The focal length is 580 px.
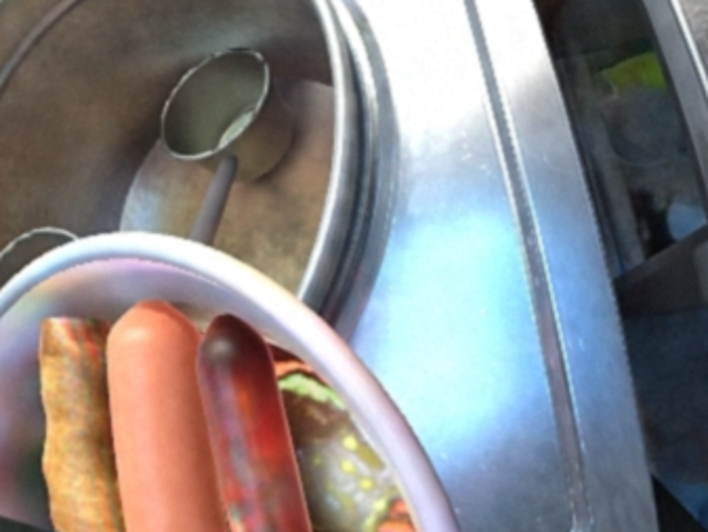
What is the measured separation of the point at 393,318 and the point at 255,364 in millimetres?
200

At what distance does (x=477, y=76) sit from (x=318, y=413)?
24.6cm

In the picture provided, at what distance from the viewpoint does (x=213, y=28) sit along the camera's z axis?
0.547 m

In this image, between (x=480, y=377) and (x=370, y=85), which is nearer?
(x=480, y=377)

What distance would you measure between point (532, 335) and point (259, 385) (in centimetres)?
20.9

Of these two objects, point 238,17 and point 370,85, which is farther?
point 238,17

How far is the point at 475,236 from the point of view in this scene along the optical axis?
31.3 cm

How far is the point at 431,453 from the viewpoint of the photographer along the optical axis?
0.306 metres

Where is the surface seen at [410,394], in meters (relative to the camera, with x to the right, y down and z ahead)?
(0.030, 0.071, 0.313)

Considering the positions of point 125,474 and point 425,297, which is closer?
point 125,474

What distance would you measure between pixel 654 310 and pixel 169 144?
48.7cm

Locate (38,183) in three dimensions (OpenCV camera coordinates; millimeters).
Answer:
(-342, -80, 559)

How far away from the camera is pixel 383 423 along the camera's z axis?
0.098m

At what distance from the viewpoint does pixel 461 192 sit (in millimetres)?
318

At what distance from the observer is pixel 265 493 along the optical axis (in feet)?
0.385

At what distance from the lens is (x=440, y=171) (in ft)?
1.061

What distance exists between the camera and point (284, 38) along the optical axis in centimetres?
54.2
